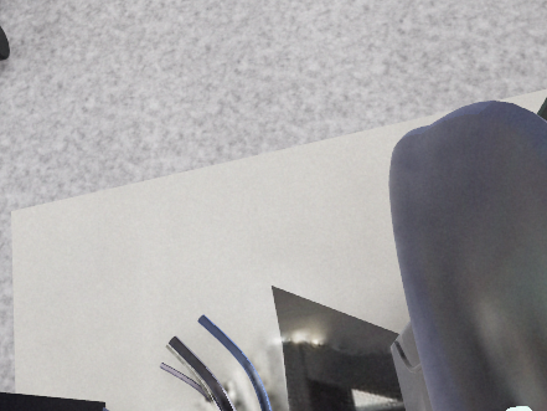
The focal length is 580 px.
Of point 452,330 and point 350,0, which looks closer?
point 452,330

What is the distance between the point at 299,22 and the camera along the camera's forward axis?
0.587 m

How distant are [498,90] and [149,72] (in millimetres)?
331

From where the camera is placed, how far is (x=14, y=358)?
0.495 meters

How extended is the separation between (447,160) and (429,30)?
0.492 meters

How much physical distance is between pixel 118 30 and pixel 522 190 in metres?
0.597

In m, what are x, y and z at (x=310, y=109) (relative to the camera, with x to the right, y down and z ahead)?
(0.034, -0.089, 0.549)

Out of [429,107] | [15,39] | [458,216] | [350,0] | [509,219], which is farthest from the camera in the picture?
[15,39]

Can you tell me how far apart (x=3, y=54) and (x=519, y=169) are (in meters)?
0.629

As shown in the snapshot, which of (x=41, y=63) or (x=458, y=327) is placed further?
(x=41, y=63)

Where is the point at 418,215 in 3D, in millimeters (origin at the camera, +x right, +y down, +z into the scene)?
(34, 2, 138)

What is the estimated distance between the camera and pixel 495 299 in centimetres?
9.3

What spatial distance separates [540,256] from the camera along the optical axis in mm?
78

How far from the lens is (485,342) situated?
10.1cm

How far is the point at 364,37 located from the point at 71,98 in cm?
29.9

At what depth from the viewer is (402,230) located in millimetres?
162

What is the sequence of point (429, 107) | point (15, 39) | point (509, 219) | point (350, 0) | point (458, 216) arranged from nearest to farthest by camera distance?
point (509, 219)
point (458, 216)
point (429, 107)
point (350, 0)
point (15, 39)

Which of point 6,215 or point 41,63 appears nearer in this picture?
point 6,215

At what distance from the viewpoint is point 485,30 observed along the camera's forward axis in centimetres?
55.7

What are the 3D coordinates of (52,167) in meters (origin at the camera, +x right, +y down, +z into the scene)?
(-0.219, -0.038, 0.563)

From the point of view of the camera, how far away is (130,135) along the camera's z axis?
56.4cm

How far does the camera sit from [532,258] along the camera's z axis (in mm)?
80

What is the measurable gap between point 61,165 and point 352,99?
28.9 centimetres
